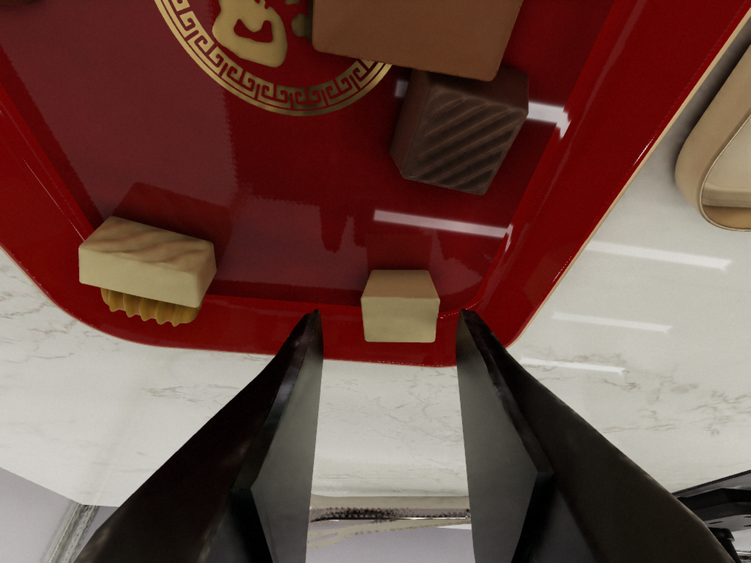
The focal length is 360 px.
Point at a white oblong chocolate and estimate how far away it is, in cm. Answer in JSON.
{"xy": [157, 250], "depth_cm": 11.4}
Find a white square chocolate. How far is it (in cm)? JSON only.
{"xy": [397, 303], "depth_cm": 12.3}
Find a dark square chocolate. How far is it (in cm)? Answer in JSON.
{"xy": [477, 125], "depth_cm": 7.7}
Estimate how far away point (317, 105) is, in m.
0.09
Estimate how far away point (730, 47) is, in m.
0.08
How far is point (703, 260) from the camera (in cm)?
13.1
